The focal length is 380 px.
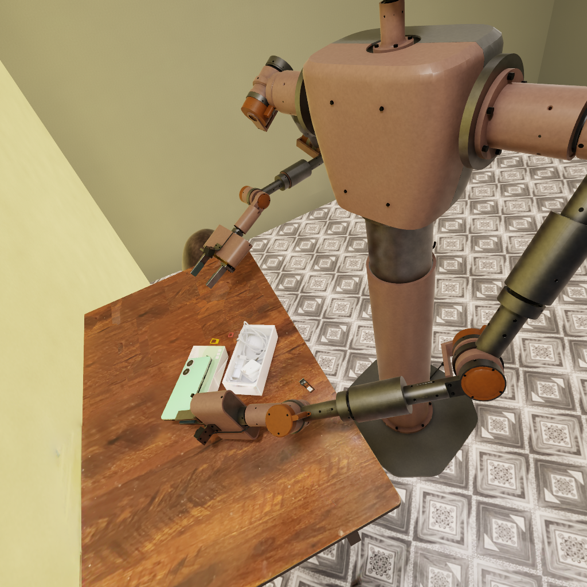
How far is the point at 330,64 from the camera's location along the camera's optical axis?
2.122 ft

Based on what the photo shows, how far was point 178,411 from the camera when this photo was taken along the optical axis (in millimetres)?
846

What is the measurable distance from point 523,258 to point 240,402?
56.9 cm

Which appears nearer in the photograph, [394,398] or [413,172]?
[394,398]

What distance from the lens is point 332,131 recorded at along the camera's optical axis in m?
0.726

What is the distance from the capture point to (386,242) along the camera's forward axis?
2.827ft

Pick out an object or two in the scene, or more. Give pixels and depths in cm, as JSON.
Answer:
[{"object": "white charging cable", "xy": [241, 338], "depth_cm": 99.4}]

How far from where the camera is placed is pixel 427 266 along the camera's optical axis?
3.041ft

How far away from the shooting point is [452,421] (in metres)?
1.453

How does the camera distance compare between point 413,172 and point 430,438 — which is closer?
point 413,172

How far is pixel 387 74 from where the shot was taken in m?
0.573

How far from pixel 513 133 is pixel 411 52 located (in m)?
0.202

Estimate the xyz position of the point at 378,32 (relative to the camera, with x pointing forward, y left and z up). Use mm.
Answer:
(721, -162, 498)

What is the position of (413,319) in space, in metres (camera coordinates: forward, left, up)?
(1.015, -0.322, -0.069)

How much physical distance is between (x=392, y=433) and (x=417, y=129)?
1203mm

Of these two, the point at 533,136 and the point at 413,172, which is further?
the point at 413,172

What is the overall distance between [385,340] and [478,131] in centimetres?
67.0

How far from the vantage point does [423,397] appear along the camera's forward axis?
579 mm
